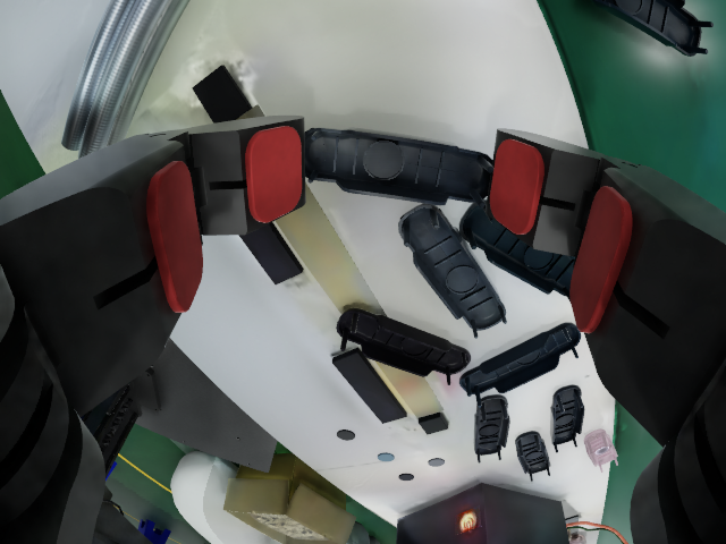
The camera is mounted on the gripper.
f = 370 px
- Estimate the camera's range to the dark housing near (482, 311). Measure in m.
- Roughly 0.211 metres.
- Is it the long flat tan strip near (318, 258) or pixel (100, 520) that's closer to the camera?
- That would be the long flat tan strip near (318, 258).
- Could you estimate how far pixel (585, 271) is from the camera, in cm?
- Its depth is about 8.2 centimetres.
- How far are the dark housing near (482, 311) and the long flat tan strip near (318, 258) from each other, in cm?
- Roughly 10.2 centimetres in a straight line.
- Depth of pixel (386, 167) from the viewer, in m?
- I'd say 0.162 metres.
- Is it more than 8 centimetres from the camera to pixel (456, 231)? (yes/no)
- Yes.
